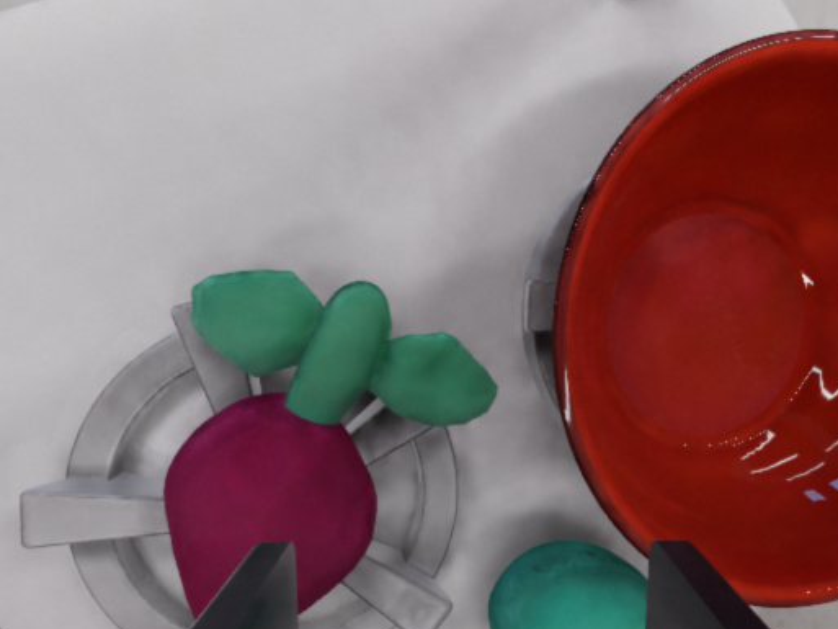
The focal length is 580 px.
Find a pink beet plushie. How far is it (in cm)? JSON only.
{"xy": [237, 468], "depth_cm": 14.6}
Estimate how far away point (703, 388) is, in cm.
21.1
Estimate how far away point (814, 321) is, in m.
0.216
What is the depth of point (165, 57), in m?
0.190
